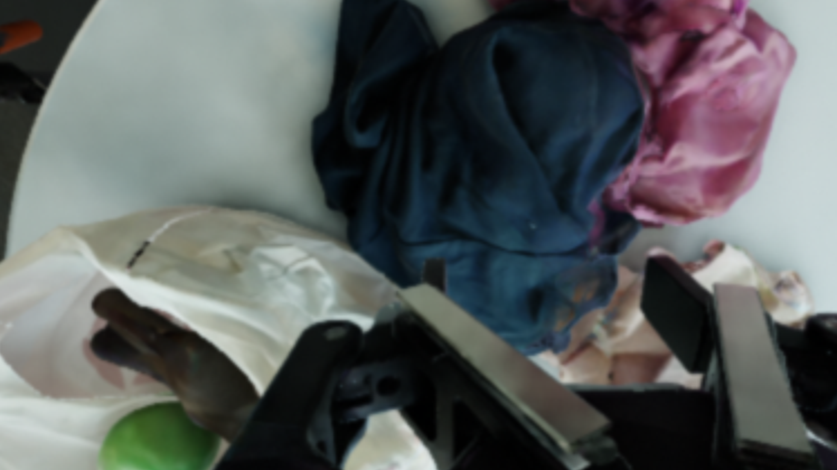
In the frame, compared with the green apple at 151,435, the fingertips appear higher.
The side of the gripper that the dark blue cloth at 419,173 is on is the left.
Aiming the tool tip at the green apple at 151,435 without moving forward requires 25.2 centimetres to the left and 18.5 centimetres down.
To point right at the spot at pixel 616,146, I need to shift 6.4 centimetres to the right and 2.6 centimetres up.
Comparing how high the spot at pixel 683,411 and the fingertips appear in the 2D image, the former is lower.
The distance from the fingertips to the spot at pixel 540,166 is 11.4 centimetres.
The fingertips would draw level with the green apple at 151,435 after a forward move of 13.1 centimetres.
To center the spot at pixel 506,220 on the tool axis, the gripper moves 0.3 centimetres to the right and 2.1 centimetres down.
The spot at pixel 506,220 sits 12.8 centimetres from the gripper's fingertips.
